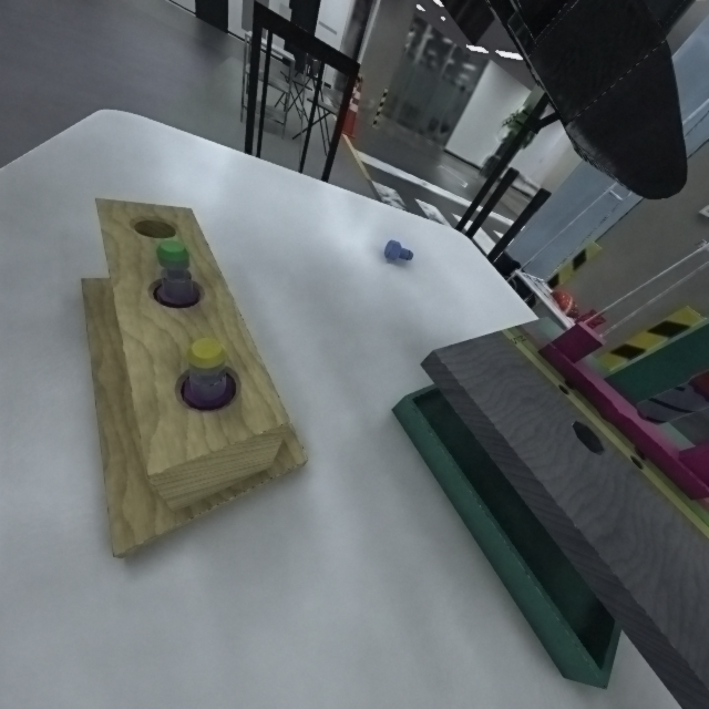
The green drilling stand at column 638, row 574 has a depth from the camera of 0.103 m.
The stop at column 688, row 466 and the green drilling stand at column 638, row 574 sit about 0.094 m from each other.
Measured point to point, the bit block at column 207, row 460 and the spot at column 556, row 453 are 0.157 m apart.
